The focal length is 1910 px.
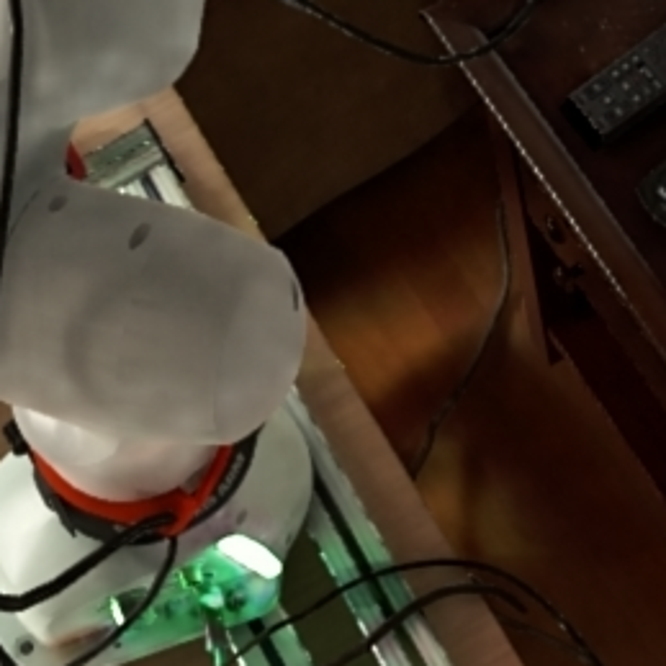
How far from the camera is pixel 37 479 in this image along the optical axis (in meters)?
1.099

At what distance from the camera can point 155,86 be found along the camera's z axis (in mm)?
857

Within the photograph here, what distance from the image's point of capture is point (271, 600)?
1.178 metres

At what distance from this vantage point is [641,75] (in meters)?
1.363

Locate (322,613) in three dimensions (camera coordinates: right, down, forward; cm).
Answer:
(-0.6, 17.9, 122.8)

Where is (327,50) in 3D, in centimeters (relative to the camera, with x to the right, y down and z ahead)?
(-0.5, -26.7, 180.3)

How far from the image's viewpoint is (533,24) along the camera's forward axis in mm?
1411

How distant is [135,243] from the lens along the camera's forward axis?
862 millimetres

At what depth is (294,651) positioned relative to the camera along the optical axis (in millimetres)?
1183

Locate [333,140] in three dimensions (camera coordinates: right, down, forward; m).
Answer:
(0.000, -0.197, 1.956)

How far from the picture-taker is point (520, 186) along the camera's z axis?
158.3cm

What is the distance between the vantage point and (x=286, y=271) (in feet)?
2.879
